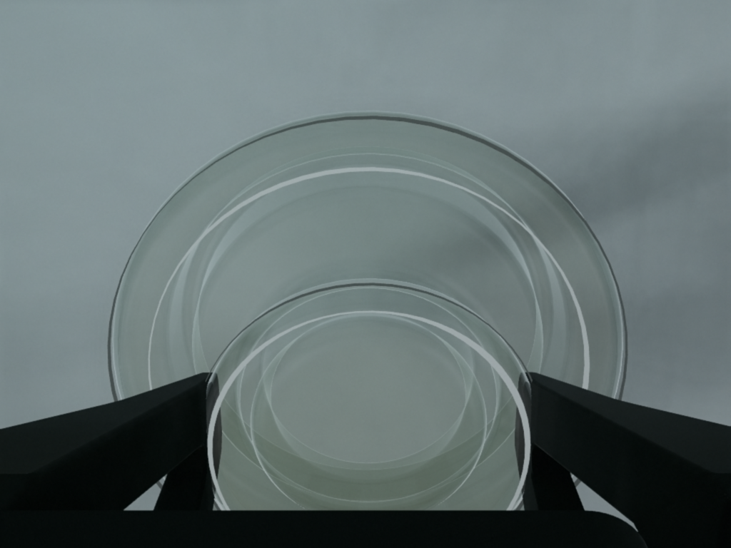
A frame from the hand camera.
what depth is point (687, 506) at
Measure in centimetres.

Approx. 7.9 centimetres

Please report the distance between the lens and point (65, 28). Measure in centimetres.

Approx. 17.3 centimetres

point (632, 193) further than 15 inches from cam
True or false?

False

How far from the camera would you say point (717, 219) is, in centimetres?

Approx. 18.7 centimetres

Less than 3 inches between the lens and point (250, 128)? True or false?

False

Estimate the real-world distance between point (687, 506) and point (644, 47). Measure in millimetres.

Approx. 118 millimetres

